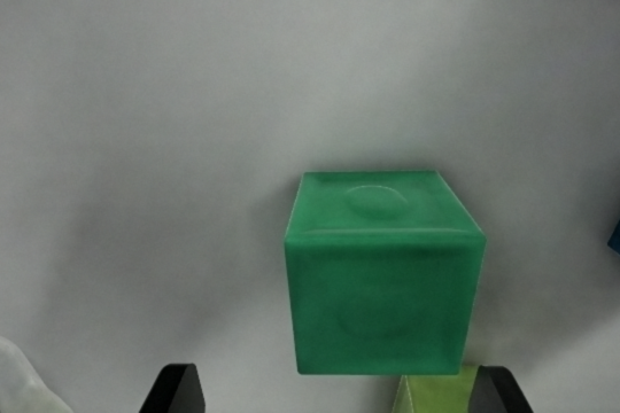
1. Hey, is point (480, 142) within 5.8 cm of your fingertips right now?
No.
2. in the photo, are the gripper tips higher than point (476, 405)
Yes.
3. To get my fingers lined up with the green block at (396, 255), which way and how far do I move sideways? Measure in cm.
1.6 cm to the right, approximately.
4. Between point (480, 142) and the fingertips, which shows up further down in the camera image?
In the camera image, the fingertips appear further down.
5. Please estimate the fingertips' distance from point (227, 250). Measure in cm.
It's 7.8 cm.
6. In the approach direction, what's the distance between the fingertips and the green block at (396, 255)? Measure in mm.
About 6 mm, forward only.
